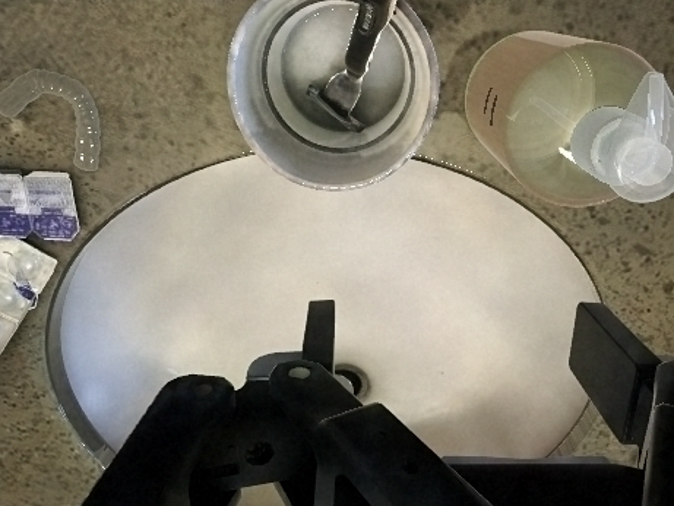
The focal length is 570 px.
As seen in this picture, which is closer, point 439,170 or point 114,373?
point 439,170

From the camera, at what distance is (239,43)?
244 mm

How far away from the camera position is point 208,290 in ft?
1.826

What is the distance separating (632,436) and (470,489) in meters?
0.071

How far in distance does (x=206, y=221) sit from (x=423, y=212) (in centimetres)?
18.9

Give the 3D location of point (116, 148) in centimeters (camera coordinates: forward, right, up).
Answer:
(37.6, -14.1, 6.7)

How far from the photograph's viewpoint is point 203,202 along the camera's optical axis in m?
0.486

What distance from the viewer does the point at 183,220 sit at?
1.619 feet

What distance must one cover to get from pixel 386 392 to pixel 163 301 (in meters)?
0.251

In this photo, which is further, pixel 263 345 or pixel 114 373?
pixel 263 345

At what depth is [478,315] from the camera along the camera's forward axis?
21.66 inches

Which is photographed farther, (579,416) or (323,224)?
(323,224)

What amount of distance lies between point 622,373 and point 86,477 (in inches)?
18.56

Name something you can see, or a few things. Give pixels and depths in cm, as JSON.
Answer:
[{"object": "razor", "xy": [341, 103], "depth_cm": 31.4}, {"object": "clear soap bottle", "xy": [548, 87], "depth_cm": 22.8}, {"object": "dental retainer", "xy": [9, 95], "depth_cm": 36.3}]

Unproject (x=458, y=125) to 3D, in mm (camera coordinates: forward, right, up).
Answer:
(356, 77, 81)

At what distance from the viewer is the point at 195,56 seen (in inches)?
13.82

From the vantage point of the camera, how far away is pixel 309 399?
0.356ft

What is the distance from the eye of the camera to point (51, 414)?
1.518ft
